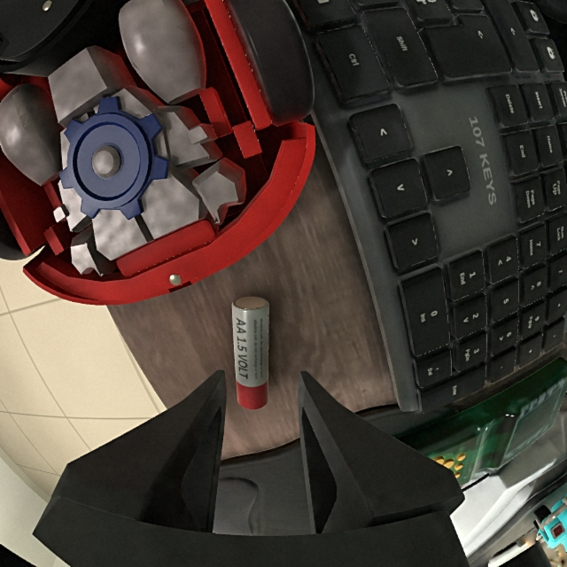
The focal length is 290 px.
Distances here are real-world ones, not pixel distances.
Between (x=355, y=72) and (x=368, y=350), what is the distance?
0.369 feet

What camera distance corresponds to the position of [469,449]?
0.423ft

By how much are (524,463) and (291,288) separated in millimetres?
234

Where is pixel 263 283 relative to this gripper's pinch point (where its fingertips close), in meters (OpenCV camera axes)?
(0.001, -0.040, 0.002)

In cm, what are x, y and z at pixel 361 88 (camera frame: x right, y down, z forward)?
(2.4, -6.1, 7.4)

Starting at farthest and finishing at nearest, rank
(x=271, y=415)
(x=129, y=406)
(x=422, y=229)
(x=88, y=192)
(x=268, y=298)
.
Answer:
(x=129, y=406) → (x=271, y=415) → (x=268, y=298) → (x=422, y=229) → (x=88, y=192)

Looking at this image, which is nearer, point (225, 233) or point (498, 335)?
point (225, 233)

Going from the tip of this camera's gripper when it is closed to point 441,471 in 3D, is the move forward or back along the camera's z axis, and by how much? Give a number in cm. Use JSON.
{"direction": "back", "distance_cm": 7.2}

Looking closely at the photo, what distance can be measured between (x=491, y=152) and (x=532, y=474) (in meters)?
0.230

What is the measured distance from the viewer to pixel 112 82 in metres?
0.051

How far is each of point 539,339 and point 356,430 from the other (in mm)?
120

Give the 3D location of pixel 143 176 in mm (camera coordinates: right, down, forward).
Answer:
(-34, -26, 62)

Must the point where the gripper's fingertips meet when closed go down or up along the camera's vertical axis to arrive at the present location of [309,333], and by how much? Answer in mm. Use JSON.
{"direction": "up", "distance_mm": 19}

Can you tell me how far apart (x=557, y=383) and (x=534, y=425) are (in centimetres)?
3.6

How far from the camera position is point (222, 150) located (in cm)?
7.9

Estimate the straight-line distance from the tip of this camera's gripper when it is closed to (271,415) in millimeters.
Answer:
37

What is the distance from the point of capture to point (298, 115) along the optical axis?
0.202 ft

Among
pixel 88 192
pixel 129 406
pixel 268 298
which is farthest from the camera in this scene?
pixel 129 406

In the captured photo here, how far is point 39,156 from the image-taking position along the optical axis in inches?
2.20

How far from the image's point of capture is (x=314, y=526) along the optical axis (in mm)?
71

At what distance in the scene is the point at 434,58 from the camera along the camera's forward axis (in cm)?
6.9

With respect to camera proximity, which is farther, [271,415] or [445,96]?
[271,415]

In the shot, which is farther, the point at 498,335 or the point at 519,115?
the point at 498,335

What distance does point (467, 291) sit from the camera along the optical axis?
97 millimetres

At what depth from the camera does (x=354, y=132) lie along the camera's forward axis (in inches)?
3.22

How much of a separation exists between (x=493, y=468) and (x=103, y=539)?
239 mm

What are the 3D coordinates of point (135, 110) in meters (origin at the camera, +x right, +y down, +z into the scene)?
(-0.037, -0.043, 0.057)
